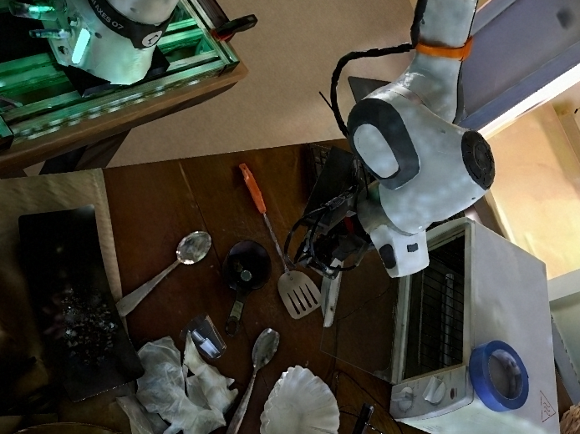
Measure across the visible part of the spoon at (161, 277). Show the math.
Physical size ≈ 19.3 cm
Opposite edges: (122, 316), (207, 233)
Size in the image = √((207 - 122)² + (316 - 233)²) = 119 px
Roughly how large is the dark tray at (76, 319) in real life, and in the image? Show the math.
Physical size ≈ 25.8 cm
Opposite edges: (49, 212), (106, 390)
Size in the image = √((106 - 49)² + (390 - 212)²) = 187 px
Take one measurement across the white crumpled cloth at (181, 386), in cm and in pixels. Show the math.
Physical size ≈ 15.5 cm
Opposite edges: (119, 406), (220, 374)
Size in the image = √((220 - 119)² + (406 - 374)²) = 106 px
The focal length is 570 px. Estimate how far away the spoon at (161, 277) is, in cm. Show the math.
Distance from the camera = focal length × physical size / size in the image = 570 × 19.3 / 119 = 92.4 cm
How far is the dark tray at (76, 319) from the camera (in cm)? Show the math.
Distance from the camera = focal length × physical size / size in the image = 570 × 25.8 / 187 = 78.6 cm
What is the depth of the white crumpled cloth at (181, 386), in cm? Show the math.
Distance from the camera = focal length × physical size / size in the image = 570 × 15.5 / 106 = 83.3 cm
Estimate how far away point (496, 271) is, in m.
1.054
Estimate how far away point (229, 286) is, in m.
0.955
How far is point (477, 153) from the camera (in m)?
0.642
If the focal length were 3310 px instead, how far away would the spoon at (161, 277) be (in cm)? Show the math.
Distance from the camera = focal length × physical size / size in the image = 3310 × 19.3 / 119 = 536.8 cm
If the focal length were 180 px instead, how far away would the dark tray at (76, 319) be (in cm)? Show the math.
Distance from the camera = focal length × physical size / size in the image = 180 × 25.8 / 187 = 24.8 cm
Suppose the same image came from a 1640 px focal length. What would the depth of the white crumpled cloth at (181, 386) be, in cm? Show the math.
Distance from the camera = focal length × physical size / size in the image = 1640 × 15.5 / 106 = 239.8 cm
